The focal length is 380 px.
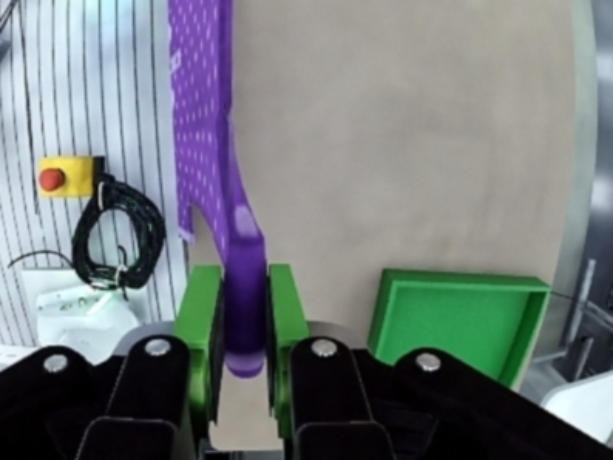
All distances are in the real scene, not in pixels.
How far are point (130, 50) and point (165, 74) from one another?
76 millimetres

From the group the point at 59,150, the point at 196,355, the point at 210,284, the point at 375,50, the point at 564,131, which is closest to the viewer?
the point at 196,355

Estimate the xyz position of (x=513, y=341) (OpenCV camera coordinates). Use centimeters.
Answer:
(37.2, 18.8, 59.5)

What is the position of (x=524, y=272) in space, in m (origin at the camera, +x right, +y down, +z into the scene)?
(0.362, 0.064, 0.565)

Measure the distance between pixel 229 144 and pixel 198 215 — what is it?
381mm

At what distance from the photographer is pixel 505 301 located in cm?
56.9

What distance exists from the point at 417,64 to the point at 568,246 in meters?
1.654

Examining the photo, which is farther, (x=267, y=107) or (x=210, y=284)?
(x=267, y=107)

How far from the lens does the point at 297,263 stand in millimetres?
507

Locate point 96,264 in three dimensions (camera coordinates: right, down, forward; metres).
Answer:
(-0.361, 0.058, 0.591)

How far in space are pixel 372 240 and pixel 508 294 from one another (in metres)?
0.264

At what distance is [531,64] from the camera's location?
0.474 meters

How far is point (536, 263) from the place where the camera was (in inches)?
22.20

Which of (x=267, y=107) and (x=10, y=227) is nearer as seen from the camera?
(x=267, y=107)

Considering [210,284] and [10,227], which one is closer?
[210,284]

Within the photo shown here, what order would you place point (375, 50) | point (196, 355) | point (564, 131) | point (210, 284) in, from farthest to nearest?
1. point (564, 131)
2. point (375, 50)
3. point (210, 284)
4. point (196, 355)

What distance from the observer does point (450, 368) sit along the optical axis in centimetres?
6.3

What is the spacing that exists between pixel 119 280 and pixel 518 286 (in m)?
0.649

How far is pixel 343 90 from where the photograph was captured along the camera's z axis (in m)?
0.454

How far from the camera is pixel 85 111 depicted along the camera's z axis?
1.764 ft

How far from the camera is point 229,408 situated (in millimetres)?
561

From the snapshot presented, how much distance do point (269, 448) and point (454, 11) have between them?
744 mm

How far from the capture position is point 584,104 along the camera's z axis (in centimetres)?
142.2
